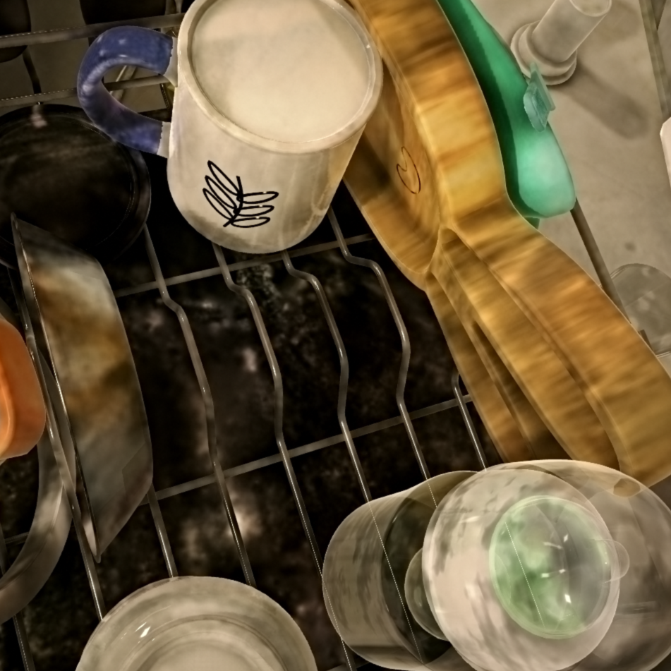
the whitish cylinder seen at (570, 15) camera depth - 19.4 inches.
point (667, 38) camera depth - 22.1 inches.
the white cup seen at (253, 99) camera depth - 11.9 inches.
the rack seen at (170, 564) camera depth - 13.2 inches.
